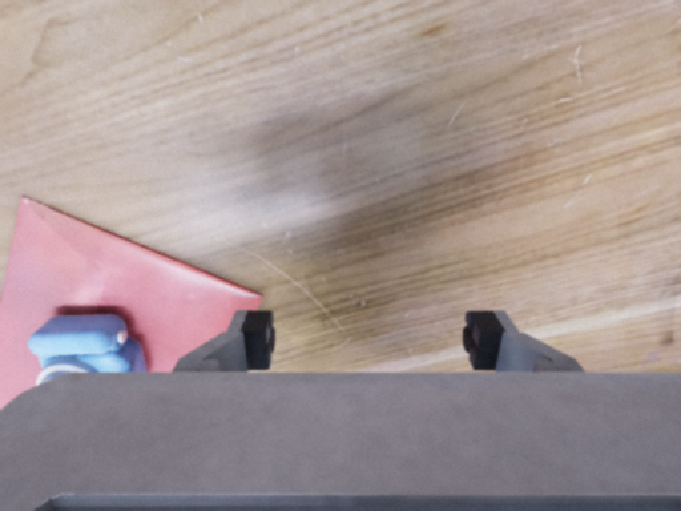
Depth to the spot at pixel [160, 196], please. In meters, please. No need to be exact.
Roughly 0.25 meters.
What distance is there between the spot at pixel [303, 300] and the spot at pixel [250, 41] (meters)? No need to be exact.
Somewhere around 0.16 meters.
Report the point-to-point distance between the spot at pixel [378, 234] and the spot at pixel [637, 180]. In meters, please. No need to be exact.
0.17 meters
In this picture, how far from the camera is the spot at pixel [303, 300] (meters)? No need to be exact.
Close to 0.29 meters.
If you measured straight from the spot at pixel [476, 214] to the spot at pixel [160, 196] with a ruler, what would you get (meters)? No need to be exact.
I get 0.20 meters.
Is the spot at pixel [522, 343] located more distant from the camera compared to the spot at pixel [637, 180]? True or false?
false
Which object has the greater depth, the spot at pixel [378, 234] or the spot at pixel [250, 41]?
It would be the spot at pixel [378, 234].
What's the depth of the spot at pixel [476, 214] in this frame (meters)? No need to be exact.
The spot at pixel [476, 214] sits about 0.27 meters away.
